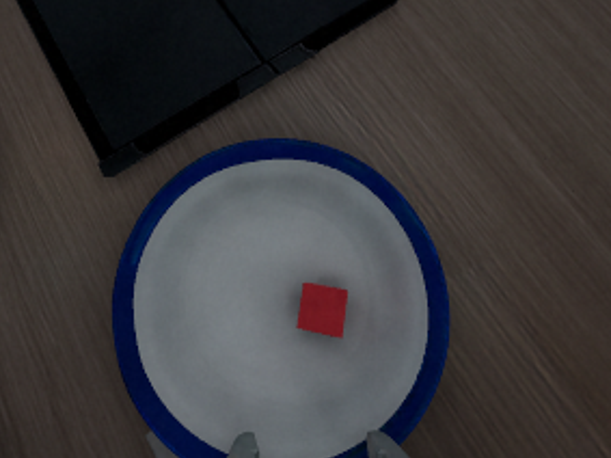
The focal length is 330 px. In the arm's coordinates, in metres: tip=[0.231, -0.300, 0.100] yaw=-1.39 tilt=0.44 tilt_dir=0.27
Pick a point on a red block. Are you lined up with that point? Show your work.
Red block: pixel (327, 314)
Going straight down, the gripper lands at: (306, 382)
Gap right in the image ≈ 0.009 m
Gap up in the image ≈ 0.033 m
Image right, in the arm's axes = (cos(yaw), sin(yaw)) = (cos(-1.39), sin(-1.39)) = (0.180, -0.984)
Image up, in the arm's axes = (-sin(yaw), cos(yaw)) = (0.984, 0.180)
Move = gap right × image right + gap up × image up = 0.009 × (0.180, -0.984) + 0.033 × (0.984, 0.180) = (0.034, -0.003) m
Goal = tip + move = (0.231, -0.300) + (0.034, -0.003) = (0.265, -0.303) m
Distance to move = √(0.034² + (-0.003)²) = 0.034 m
Lined up (within 0.02 m)? 0.034 ≥ 0.02, so no
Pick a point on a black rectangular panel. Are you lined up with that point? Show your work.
Black rectangular panel: pixel (178, 18)
Going straight down, the gripper lands at: (306, 382)
Gap right in the image ≈ -0.075 m
Gap up in the image ≈ 0.208 m
Image right, in the arm's axes = (cos(yaw), sin(yaw)) = (cos(-1.39), sin(-1.39)) = (0.180, -0.984)
Image up, in the arm's axes = (-sin(yaw), cos(yaw)) = (0.984, 0.180)
Move = gap right × image right + gap up × image up = -0.075 × (0.180, -0.984) + 0.208 × (0.984, 0.180) = (0.191, 0.111) m
Goal = tip + move = (0.231, -0.300) + (0.191, 0.111) = (0.422, -0.189) m
Distance to move = √(0.191² + 0.111²) = 0.221 m
Lined up (within 0.02 m)? 0.221 ≥ 0.02, so no
